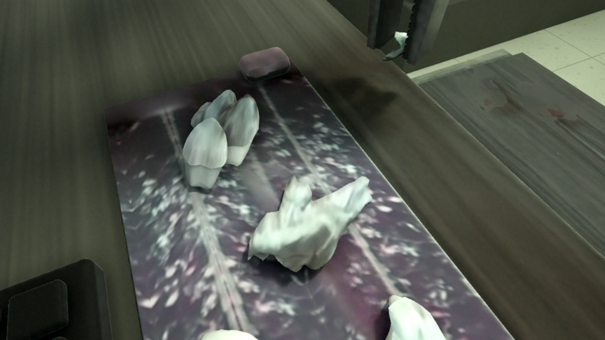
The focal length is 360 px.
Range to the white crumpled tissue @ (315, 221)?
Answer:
About 15.2 centimeters
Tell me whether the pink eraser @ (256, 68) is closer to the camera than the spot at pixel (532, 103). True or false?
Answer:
True
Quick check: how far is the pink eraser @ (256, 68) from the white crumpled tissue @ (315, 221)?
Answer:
About 11.0 centimeters
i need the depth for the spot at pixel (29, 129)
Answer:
About 20.8 centimeters
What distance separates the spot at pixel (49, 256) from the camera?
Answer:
About 15.7 centimeters
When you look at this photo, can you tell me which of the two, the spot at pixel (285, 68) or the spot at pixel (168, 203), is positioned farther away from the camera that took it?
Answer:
The spot at pixel (285, 68)
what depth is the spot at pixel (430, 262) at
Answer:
About 14.8 centimeters
